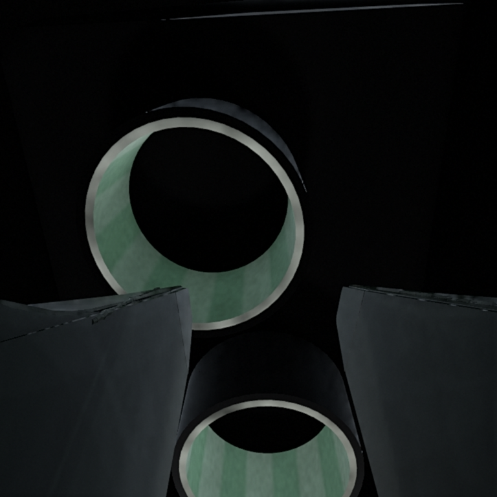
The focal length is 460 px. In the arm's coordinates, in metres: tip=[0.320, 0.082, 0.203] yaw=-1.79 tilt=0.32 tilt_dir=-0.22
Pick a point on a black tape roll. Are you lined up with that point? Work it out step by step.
Black tape roll: pixel (213, 309)
Where the gripper would land: (256, 175)
Gap right in the image ≈ -0.018 m
Gap up in the image ≈ -0.048 m
Image right, in the arm's axes = (cos(yaw), sin(yaw)) = (cos(-1.79), sin(-1.79)) = (-0.217, -0.976)
Image up, in the arm's axes = (-sin(yaw), cos(yaw)) = (0.976, -0.217)
Move = gap right · image right + gap up · image up = -0.018 · (-0.217, -0.976) + (-0.048) · (0.976, -0.217) = (-0.043, 0.028) m
Target = tip + move = (0.320, 0.082) + (-0.043, 0.028) = (0.277, 0.110) m
Distance to move = √((-0.043)² + 0.028²) = 0.051 m
Lined up (within 0.02 m)? 0.051 ≥ 0.02, so no
